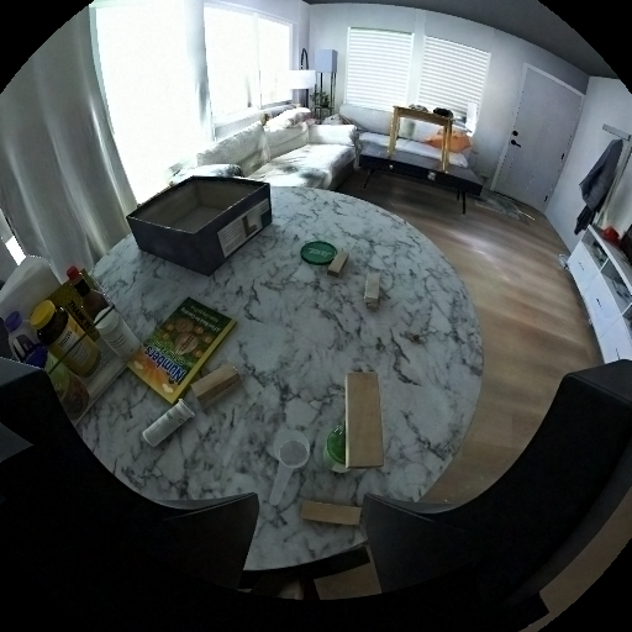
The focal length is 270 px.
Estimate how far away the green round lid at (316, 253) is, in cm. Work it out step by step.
Actual size ≈ 8.6 cm
Edge pixels: (300, 253), (336, 253)
Size in the image = 336 − 300 = 36 px
Distance = focal length × actual size ÷ size in the image = 270 × 8.6 ÷ 36 = 64.5 cm
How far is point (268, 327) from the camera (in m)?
0.475
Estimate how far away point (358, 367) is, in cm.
42.7
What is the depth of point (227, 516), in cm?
6.5
